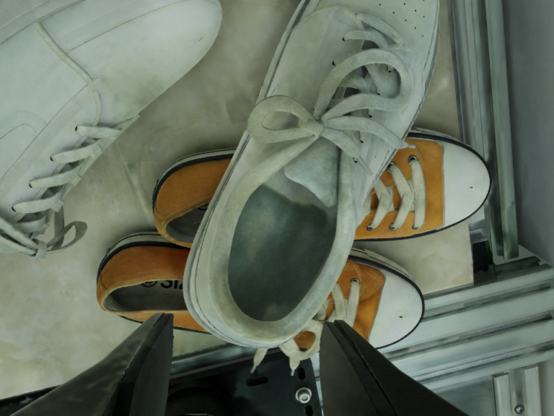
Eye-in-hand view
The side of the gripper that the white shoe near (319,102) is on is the right.
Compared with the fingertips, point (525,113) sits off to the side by 22.1 cm right.
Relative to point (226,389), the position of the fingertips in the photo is higher.
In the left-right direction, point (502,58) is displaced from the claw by 19.7 cm right.
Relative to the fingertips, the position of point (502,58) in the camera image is higher.
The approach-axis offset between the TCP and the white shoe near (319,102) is 16.1 cm.
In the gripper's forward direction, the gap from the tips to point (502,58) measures 34.0 cm.
